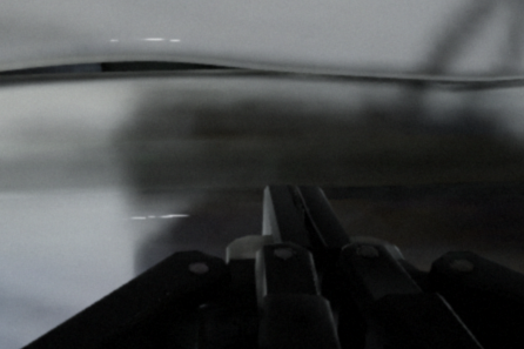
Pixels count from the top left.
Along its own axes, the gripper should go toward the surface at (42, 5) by 8.6 cm left and 4.6 cm up.
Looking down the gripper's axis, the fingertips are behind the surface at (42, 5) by 10.2 cm.
